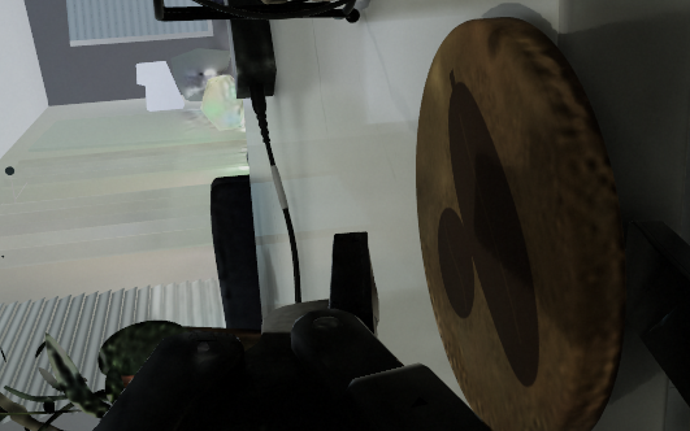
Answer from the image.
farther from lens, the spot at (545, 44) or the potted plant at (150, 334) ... the potted plant at (150, 334)
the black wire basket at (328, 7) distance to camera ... 0.291 m
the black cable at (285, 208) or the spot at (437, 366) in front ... the spot at (437, 366)
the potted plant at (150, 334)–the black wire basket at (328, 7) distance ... 0.564 m
